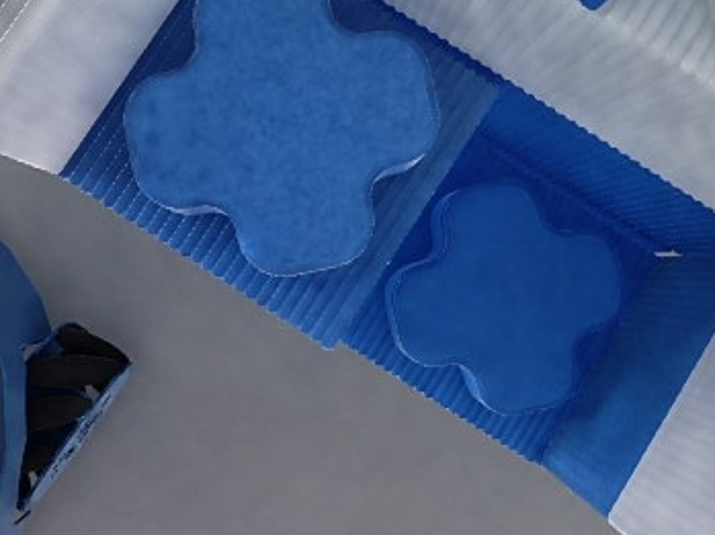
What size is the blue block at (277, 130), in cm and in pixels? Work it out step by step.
True size ≈ 15.1 cm
Opposite edges: (147, 44), (414, 221)
Size in the image = √((414 − 147)² + (221 − 44)²) = 320 px
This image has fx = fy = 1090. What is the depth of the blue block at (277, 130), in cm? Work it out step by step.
Distance = focal length × true size / size in the image = 1090 × 15.1 / 320 = 51.4 cm
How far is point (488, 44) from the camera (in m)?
0.490
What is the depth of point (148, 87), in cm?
46.5
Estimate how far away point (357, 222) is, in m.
0.470
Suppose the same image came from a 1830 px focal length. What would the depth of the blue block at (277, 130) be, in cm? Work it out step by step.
Distance = focal length × true size / size in the image = 1830 × 15.1 / 320 = 86.4 cm
